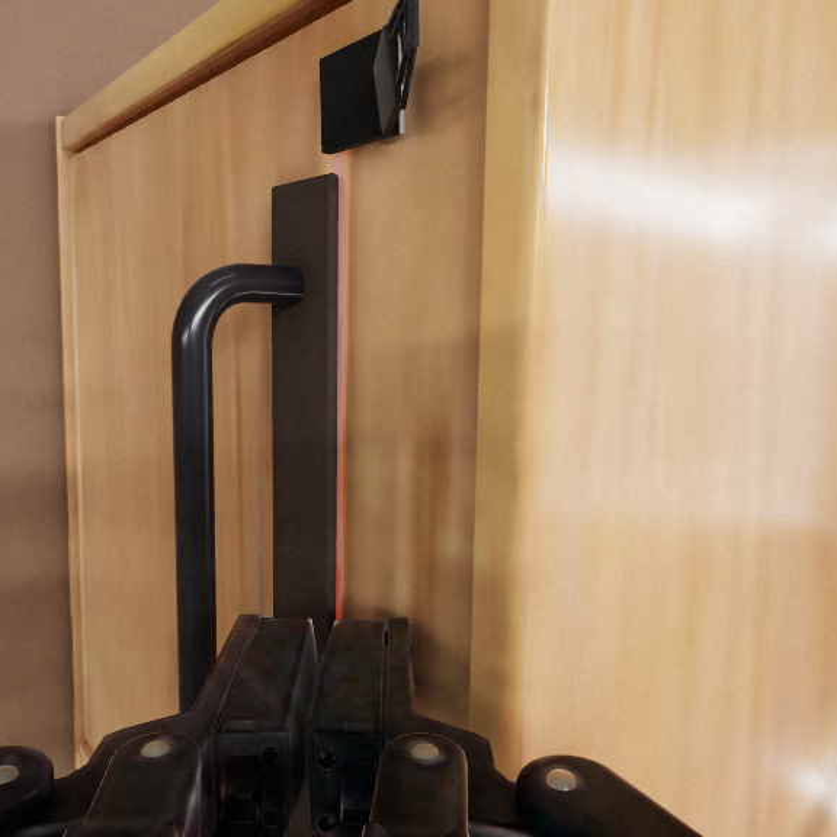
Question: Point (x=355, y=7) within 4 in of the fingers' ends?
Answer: no

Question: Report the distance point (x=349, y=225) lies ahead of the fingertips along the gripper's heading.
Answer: 2.5 cm

